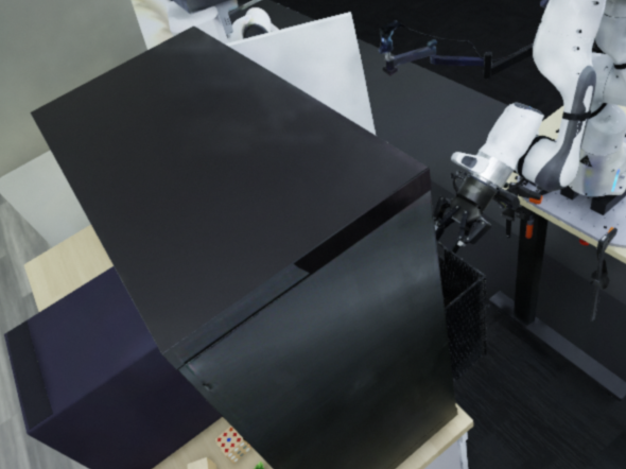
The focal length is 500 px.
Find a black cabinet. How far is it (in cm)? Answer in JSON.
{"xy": [276, 311], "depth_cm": 61.7}
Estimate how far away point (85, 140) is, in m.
0.893
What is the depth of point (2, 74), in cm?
145.4
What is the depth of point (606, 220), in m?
1.482
